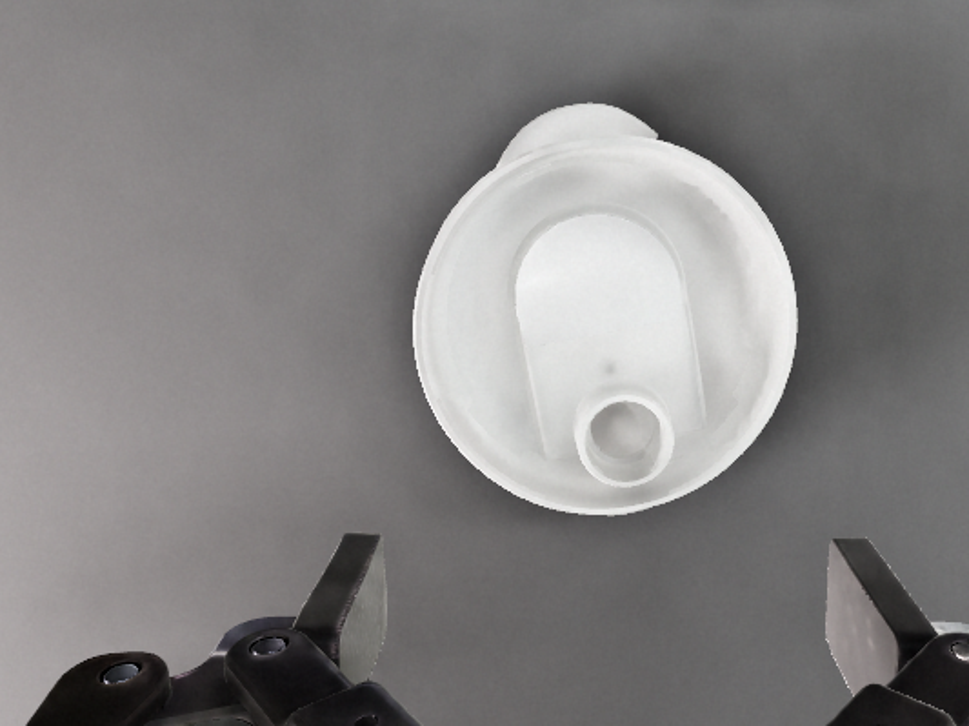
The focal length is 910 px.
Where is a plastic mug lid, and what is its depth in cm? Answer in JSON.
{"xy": [619, 333], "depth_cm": 21.3}
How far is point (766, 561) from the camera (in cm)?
24.0
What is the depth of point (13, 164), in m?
0.21
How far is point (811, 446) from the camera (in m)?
0.23
